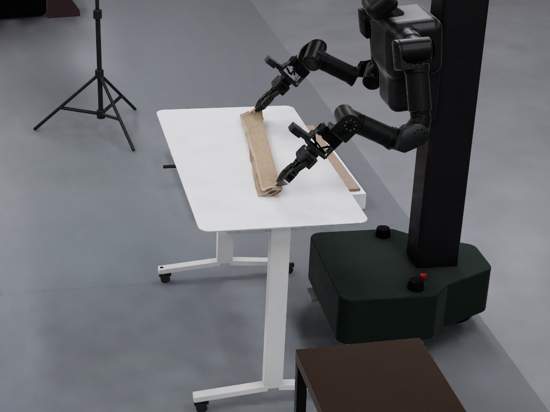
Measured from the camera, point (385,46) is 4.31 m away.
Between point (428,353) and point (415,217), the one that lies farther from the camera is point (415,217).
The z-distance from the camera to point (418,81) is 4.17 m.
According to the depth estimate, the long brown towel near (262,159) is 4.50 m from the camera.
